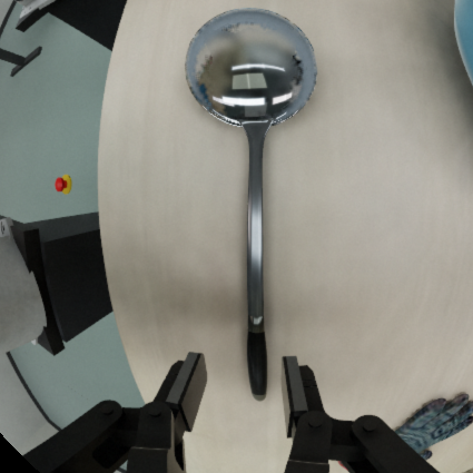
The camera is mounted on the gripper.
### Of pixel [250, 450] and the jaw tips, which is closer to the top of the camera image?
The jaw tips

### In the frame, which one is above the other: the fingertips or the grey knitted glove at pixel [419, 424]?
The fingertips

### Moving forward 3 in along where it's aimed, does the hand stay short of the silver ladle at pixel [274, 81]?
Nope

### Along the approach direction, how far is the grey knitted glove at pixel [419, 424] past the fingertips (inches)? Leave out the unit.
1.0

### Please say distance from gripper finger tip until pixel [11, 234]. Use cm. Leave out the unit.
30.9

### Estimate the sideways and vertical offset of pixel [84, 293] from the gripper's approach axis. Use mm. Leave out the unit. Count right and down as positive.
[-241, 51]

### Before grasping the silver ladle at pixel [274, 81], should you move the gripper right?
Yep

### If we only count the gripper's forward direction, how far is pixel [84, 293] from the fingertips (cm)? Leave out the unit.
15.1

